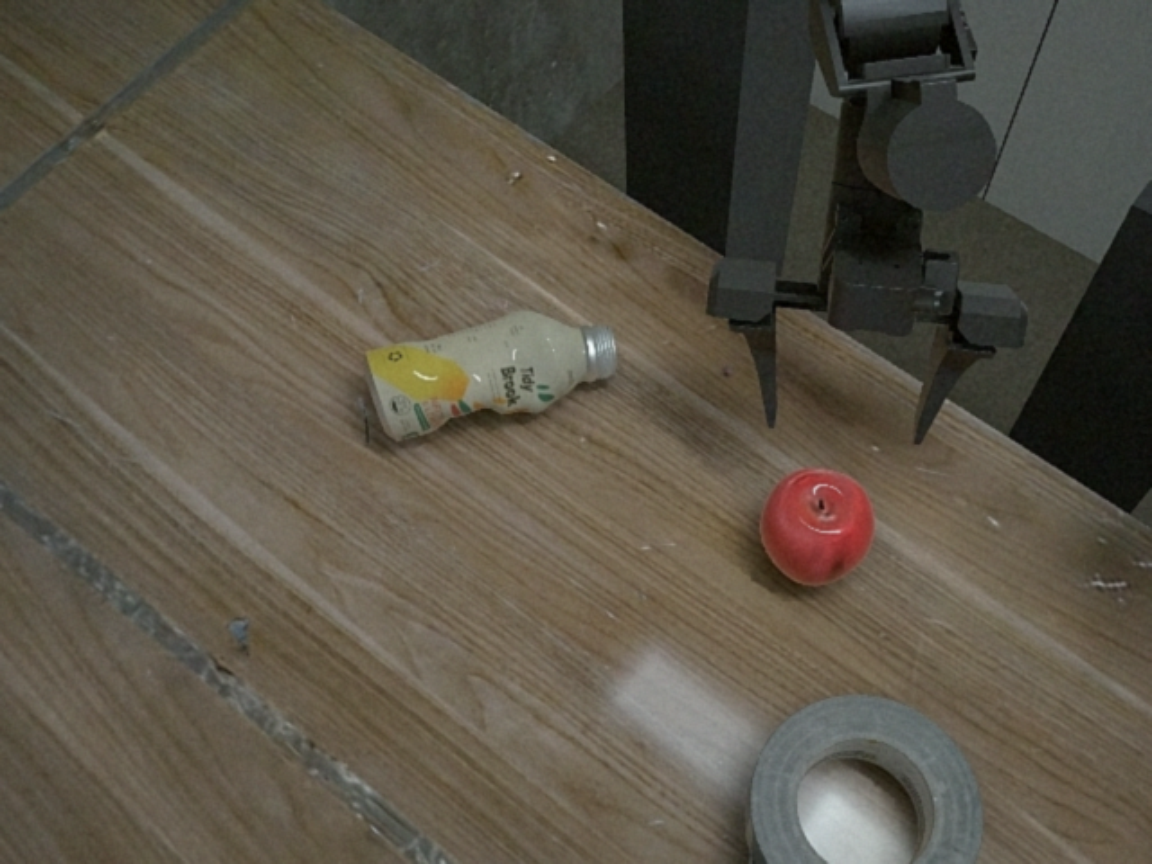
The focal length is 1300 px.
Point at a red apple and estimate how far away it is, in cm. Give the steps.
Location: (798, 517)
Edge pixels: (817, 468), (817, 585)
Apparent size = 585 - 468 = 117 px
Actual size ≈ 7.5 cm
Depth = focal length × actual size / apparent size = 1300 × 7.5 / 117 = 83.3 cm
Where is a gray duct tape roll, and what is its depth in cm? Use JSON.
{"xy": [789, 760], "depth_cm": 76.8}
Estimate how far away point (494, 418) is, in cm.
94.0
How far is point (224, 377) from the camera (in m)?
0.967
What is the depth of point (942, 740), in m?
0.769
